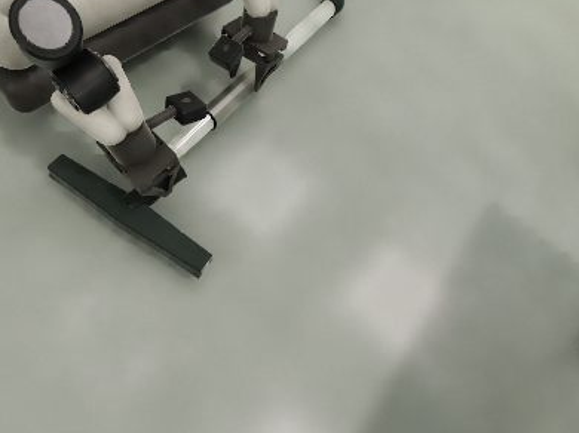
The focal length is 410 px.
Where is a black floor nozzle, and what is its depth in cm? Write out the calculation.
Location: (104, 197)
Edges: (55, 158), (212, 258)
Apparent size = √((212 - 55)² + (258 - 158)²) = 186 px
True size ≈ 27.5 cm
Distance = focal length × true size / apparent size = 410 × 27.5 / 186 = 60.6 cm
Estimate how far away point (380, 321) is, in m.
0.657
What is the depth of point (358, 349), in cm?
63.0
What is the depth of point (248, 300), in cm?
62.8
